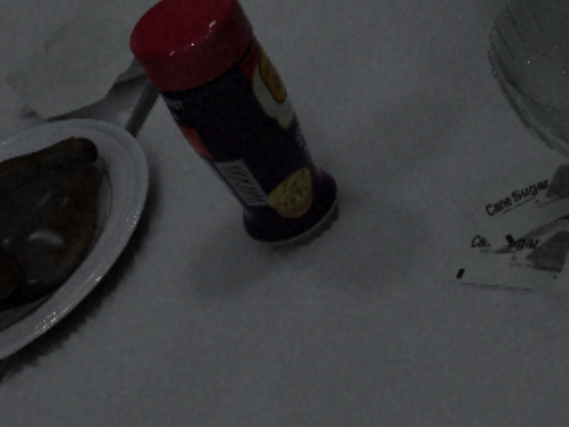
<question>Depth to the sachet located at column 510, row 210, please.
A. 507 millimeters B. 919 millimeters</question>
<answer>A</answer>
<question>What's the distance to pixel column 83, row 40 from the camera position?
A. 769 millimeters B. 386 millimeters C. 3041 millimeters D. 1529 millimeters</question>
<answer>A</answer>
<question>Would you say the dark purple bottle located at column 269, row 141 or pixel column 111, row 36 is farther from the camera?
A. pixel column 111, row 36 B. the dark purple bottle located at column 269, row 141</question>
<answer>A</answer>
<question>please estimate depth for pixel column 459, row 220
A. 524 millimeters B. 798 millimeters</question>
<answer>A</answer>
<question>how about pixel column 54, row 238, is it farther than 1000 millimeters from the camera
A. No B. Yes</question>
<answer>A</answer>
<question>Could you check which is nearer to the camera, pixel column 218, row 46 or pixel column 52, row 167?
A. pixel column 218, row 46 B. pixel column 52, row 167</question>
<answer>A</answer>
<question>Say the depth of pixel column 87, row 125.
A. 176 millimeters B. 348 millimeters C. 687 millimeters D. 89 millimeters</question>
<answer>C</answer>
